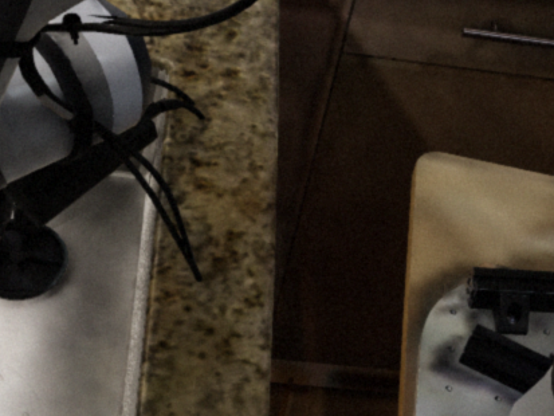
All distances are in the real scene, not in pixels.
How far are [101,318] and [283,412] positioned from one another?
830mm

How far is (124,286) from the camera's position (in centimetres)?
122.6

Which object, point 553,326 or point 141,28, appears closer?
point 141,28

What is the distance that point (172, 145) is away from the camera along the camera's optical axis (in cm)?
114.0

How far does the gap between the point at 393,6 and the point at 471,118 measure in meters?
0.193

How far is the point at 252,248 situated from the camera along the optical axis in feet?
3.538

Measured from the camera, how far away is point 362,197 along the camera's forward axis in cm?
166.0

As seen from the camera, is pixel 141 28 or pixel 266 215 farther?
pixel 266 215

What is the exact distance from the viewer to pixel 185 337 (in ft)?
3.318

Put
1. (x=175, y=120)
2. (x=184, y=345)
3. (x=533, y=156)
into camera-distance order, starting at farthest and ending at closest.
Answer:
1. (x=533, y=156)
2. (x=175, y=120)
3. (x=184, y=345)

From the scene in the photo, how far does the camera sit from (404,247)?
1730 millimetres

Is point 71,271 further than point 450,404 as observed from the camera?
Yes

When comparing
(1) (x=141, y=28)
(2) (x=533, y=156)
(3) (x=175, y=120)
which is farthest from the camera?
(2) (x=533, y=156)

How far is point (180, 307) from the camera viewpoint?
102.9 cm

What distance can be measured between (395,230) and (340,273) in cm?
10.9

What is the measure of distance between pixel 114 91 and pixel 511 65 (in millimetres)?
670

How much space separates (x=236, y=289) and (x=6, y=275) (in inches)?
10.14

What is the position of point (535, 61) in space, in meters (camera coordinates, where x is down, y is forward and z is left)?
(-0.161, 1.490, -0.284)

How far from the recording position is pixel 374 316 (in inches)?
72.35

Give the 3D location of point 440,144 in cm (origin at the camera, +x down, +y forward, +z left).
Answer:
(-7.5, 158.9, -19.2)

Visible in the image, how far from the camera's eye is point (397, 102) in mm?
1539

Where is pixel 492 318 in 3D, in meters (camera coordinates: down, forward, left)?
(0.092, 1.124, -0.180)

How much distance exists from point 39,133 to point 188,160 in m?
0.233
